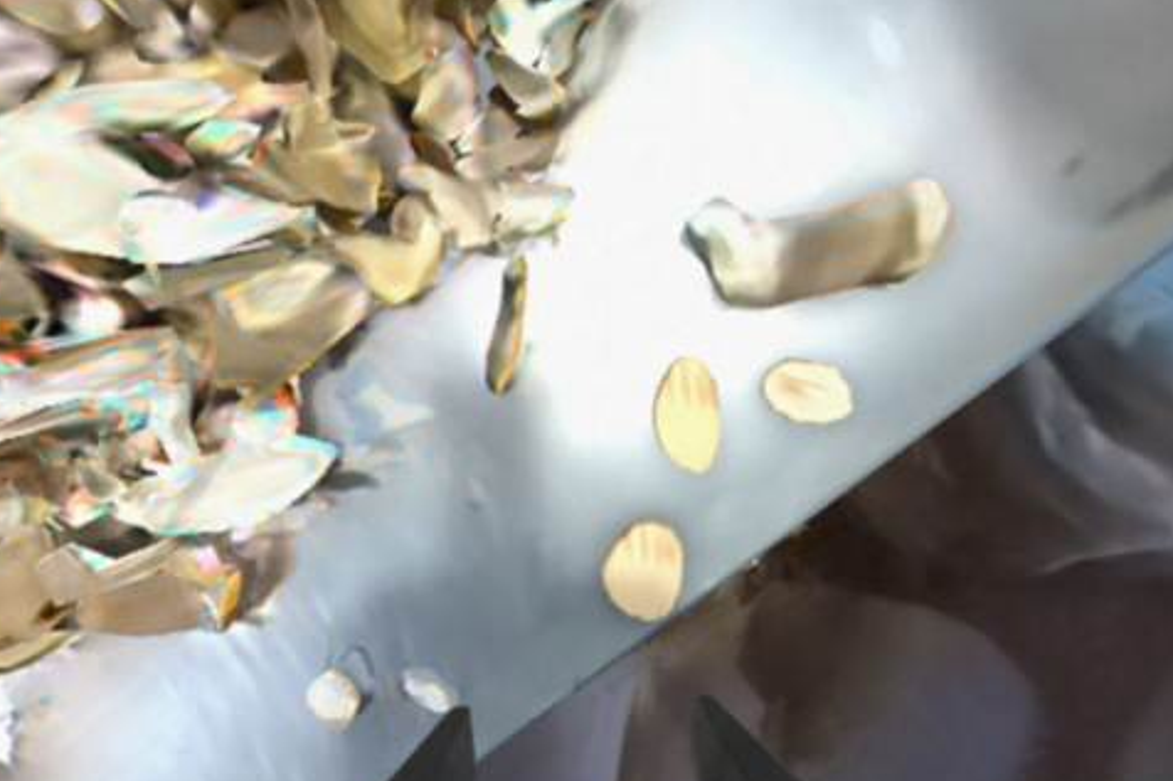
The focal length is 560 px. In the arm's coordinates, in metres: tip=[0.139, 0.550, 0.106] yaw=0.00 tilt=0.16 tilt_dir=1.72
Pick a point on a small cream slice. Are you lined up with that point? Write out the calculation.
Small cream slice: at (792, 400)
Where the gripper would land: (582, 576)
Gap right in the image ≈ 0.060 m
Gap up in the image ≈ 0.052 m
Image right, in the arm's axes = (cos(yaw), sin(yaw)) = (cos(0.00), sin(0.00)) = (1.000, 0.000)
Image up, in the arm's axes = (-sin(yaw), cos(yaw)) = (0.000, 1.000)
Move = gap right · image right + gap up · image up = 0.060 · (1.000, 0.000) + 0.052 · (0.000, 1.000) = (0.060, 0.052) m
Goal = tip + move = (0.139, 0.550) + (0.060, 0.052) = (0.199, 0.602) m
Distance to move = √(0.060² + 0.052²) = 0.079 m
Lined up (within 0.02 m)? 0.079 ≥ 0.02, so no
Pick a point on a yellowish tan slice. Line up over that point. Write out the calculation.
Yellowish tan slice: at (683, 400)
Where the gripper would land: (582, 576)
Gap right in the image ≈ 0.030 m
Gap up in the image ≈ 0.053 m
Image right, in the arm's axes = (cos(yaw), sin(yaw)) = (cos(0.00), sin(0.00)) = (1.000, 0.000)
Image up, in the arm's axes = (-sin(yaw), cos(yaw)) = (0.000, 1.000)
Move = gap right · image right + gap up · image up = 0.030 · (1.000, 0.000) + 0.053 · (0.000, 1.000) = (0.030, 0.053) m
Goal = tip + move = (0.139, 0.550) + (0.030, 0.053) = (0.169, 0.603) m
Distance to move = √(0.030² + 0.053²) = 0.061 m
Lined up already (within 0.02 m)? 0.061 ≥ 0.02, so no
